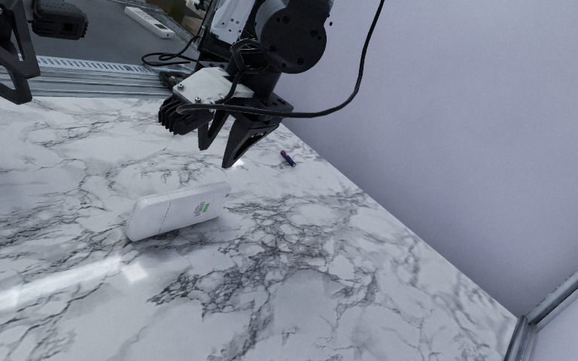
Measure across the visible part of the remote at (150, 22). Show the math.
Physical span: about 14.0 cm
Opposite edges: (126, 6), (172, 38)
Span in the image = sqrt((172 - 126)^2 + (38 - 6)^2) = 56 px
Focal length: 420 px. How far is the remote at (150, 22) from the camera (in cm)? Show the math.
Distance = focal length * physical span / span in the image = 420 * 14.0 / 56 = 105.0 cm
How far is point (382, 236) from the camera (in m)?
0.743
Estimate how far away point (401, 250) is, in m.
0.735
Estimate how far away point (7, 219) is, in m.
0.415
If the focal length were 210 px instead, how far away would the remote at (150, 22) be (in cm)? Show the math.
Distance = focal length * physical span / span in the image = 210 * 14.0 / 56 = 52.5 cm
